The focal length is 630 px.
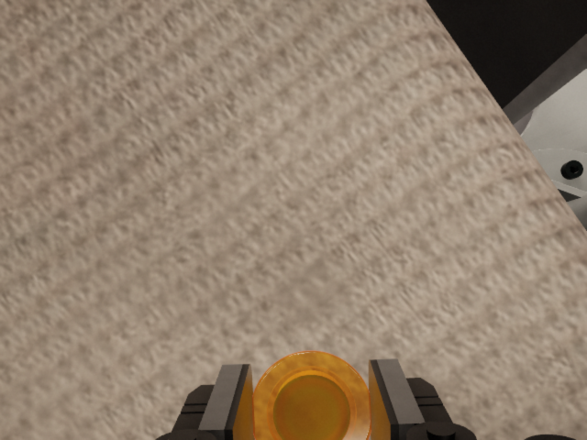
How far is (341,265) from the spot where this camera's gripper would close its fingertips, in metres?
0.07

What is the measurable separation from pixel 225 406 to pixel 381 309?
0.299 ft

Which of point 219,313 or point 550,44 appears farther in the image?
point 550,44

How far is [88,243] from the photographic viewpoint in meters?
0.21

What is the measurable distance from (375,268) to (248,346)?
50 millimetres

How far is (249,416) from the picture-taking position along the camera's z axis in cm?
14.8

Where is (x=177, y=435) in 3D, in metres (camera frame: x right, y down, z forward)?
(-0.021, 0.038, 0.112)

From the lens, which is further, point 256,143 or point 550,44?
point 550,44

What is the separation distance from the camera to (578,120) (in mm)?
913

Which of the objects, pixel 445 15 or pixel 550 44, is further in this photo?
pixel 445 15

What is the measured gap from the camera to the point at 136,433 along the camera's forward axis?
0.21 metres

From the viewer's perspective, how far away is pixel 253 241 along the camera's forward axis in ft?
0.70

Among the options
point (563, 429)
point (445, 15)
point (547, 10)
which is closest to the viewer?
point (563, 429)

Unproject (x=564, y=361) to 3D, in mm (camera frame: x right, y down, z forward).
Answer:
(88, 46, 205)

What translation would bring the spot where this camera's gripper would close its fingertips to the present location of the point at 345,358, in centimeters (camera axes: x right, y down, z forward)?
(1.3, 0.0, 5.8)

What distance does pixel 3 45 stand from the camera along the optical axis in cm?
22.1

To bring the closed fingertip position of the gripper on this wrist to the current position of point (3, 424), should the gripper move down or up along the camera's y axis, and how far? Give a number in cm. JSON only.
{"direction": "down", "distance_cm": 2.3}

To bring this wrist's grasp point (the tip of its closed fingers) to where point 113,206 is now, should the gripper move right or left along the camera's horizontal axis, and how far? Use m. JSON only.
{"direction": "left", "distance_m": 0.066}

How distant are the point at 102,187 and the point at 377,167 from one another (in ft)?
0.31

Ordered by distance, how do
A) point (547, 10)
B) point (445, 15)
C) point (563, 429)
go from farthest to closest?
1. point (445, 15)
2. point (547, 10)
3. point (563, 429)

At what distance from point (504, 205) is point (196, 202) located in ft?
0.34

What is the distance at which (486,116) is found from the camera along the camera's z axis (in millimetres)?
213

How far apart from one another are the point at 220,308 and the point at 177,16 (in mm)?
102

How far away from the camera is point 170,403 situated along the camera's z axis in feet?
0.68

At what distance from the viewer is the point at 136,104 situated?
21.8 centimetres

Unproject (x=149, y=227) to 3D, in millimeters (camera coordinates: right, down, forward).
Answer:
(-49, 3, 214)

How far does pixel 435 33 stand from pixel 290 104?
56mm
